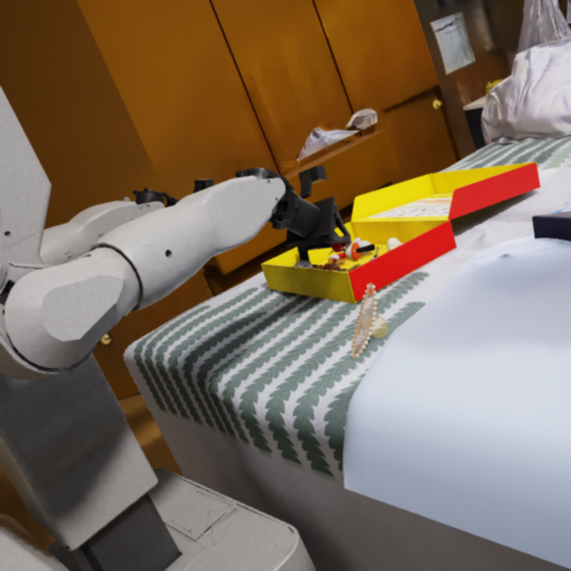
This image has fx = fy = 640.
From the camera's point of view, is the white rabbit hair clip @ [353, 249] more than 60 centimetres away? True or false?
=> True.
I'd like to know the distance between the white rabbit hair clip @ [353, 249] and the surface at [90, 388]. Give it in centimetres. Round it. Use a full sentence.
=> Measured in 3D, the distance from the white rabbit hair clip @ [353, 249] to the surface at [90, 388] is 68 centimetres.
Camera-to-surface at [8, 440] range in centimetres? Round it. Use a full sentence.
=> Along the camera's viewing axis, the surface at [8, 440] is 83 centimetres out.
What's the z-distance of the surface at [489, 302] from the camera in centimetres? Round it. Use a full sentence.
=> Measured from the camera, the surface at [489, 302] is 75 centimetres away.
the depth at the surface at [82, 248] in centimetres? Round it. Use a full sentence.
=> The surface at [82, 248] is at a depth of 121 centimetres.
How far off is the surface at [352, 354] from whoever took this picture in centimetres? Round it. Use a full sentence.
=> Seen from the camera, the surface at [352, 354] lies at a depth of 95 centimetres.
